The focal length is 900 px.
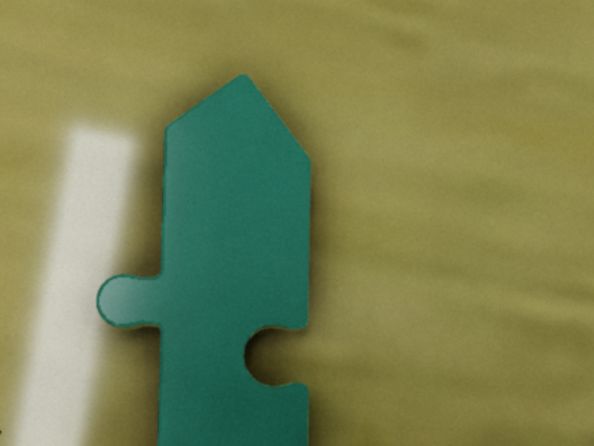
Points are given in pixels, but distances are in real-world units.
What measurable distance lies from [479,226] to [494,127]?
16mm

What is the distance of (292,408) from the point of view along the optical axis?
12.8cm

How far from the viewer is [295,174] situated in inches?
5.27

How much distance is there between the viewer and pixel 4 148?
137mm

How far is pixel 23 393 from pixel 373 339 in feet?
0.173

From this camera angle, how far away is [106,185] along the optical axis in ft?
0.451

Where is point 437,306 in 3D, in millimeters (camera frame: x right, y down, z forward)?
(21, 13, 138)

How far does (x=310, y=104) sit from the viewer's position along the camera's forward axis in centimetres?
14.2

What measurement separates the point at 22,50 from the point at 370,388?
0.075 meters

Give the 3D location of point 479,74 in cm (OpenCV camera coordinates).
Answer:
(2.9, -2.4, 14.6)

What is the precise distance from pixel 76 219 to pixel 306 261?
36 millimetres

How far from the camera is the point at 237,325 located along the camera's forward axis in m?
0.129

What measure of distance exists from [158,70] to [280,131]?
0.90 inches

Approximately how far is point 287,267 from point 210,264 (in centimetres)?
1.1

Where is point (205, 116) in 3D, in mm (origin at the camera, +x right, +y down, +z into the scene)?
(-14, -16, 134)

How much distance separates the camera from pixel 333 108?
143 mm

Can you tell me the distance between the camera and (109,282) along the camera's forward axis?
129 mm

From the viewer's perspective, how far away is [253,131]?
0.134m
